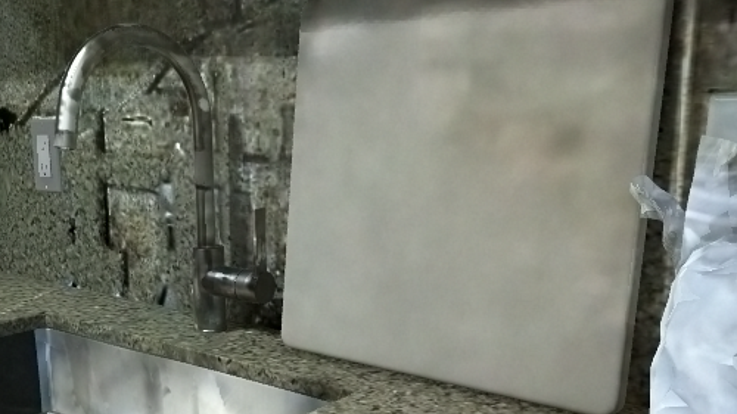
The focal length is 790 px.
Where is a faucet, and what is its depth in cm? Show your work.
Pixel: (223, 279)
Opposite edges: (218, 244), (218, 332)
Span in the image = 332 - 244 = 88 px
Physical span ≈ 10.9 cm
Depth = focal length · physical span / span in the image = 790 · 10.9 / 88 = 97.9 cm
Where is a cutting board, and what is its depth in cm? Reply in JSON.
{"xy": [435, 121], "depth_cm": 76.0}
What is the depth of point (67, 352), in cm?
108.2
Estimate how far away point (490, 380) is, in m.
0.739
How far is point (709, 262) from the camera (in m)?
0.437
